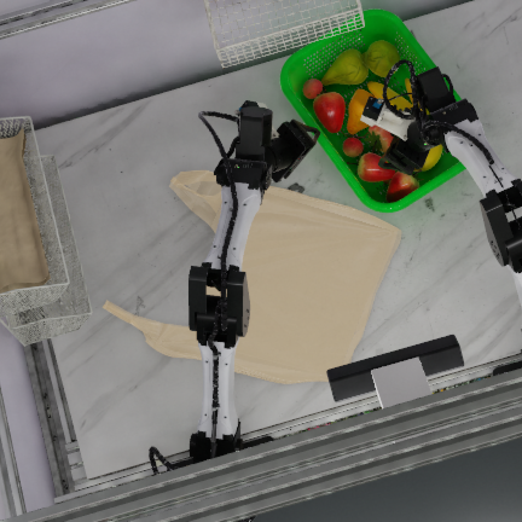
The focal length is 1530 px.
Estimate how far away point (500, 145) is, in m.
2.924
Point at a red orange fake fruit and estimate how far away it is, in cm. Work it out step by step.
Position in the image: (373, 174)
Edge pixels: (359, 156), (384, 181)
Apparent span = √((384 − 359)² + (181 − 156)²) = 35 px
Physical span ≈ 7.0 cm
Depth = focal length × physical span / apparent span = 1530 × 7.0 / 35 = 306.0 cm
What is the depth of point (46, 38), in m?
2.758
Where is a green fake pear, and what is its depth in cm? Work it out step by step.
Position in the image: (358, 68)
Edge pixels: (329, 67), (367, 65)
Apparent span = √((367 − 329)² + (67 − 65)²) = 38 px
Physical span ≈ 7.4 cm
Depth = focal length × physical span / apparent span = 1530 × 7.4 / 38 = 297.9 cm
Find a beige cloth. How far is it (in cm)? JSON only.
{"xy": [15, 227], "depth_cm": 260.4}
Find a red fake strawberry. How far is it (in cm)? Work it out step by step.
Position in the image: (334, 106)
Edge pixels: (323, 125), (335, 92)
Apparent span = √((335 − 323)² + (125 − 92)²) = 35 px
Physical span ≈ 6.7 cm
Depth = focal length × physical span / apparent span = 1530 × 6.7 / 35 = 292.9 cm
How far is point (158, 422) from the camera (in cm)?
279.5
